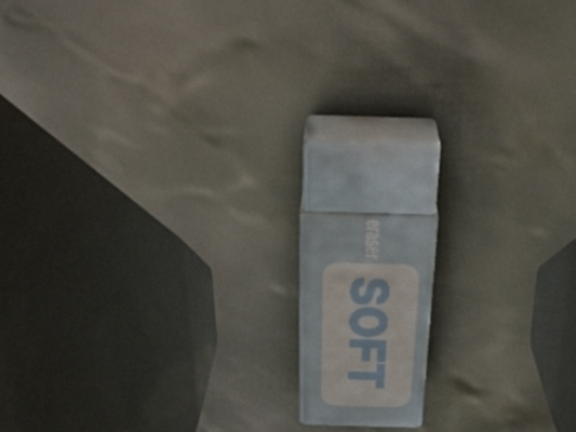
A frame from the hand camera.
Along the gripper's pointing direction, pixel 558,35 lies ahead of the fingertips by 2.4cm.
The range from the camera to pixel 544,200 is 12.9cm.
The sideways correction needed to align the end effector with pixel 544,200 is 2.6cm to the right.
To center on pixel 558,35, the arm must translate right.
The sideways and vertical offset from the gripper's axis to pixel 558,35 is 2.6cm to the right and 2.7cm up.
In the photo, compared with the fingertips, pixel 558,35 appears higher.
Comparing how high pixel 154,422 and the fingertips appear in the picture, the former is lower.
